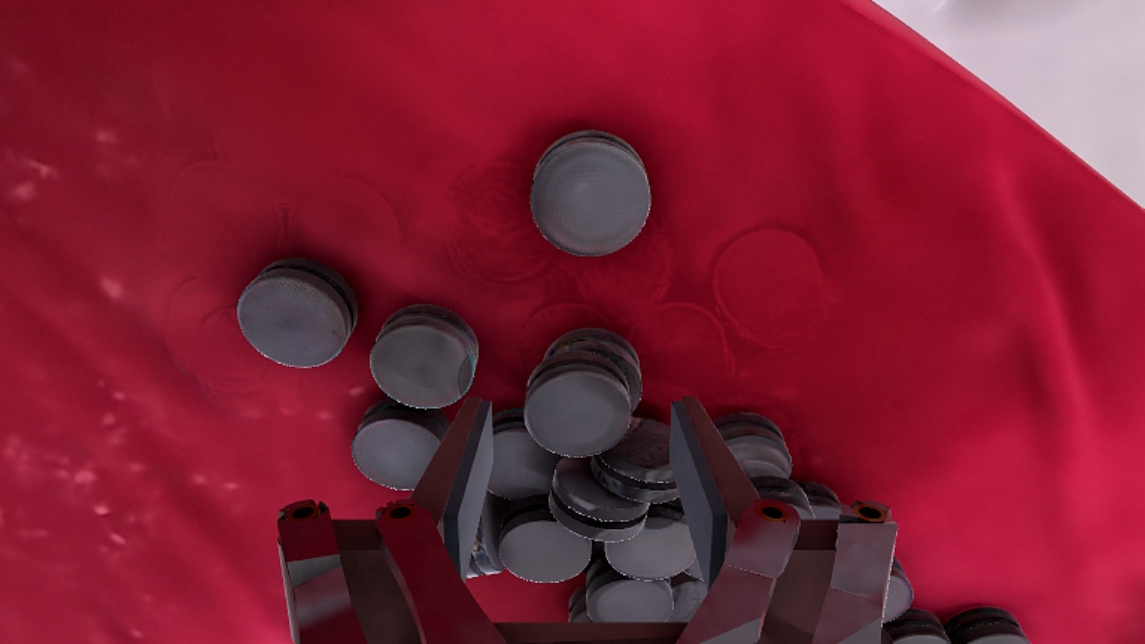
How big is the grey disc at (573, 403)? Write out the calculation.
True size ≈ 3.2 cm
Edge pixels: (524, 403), (630, 403)
Apparent size = 630 - 524 = 106 px
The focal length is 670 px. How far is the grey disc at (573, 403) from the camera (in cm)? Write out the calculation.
Depth = focal length · true size / apparent size = 670 · 3.2 / 106 = 20.2 cm
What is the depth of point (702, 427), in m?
0.173
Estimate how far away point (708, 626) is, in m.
0.097
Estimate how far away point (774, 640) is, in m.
0.128
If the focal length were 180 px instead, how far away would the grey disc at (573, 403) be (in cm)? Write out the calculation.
Depth = focal length · true size / apparent size = 180 · 3.2 / 106 = 5.4 cm
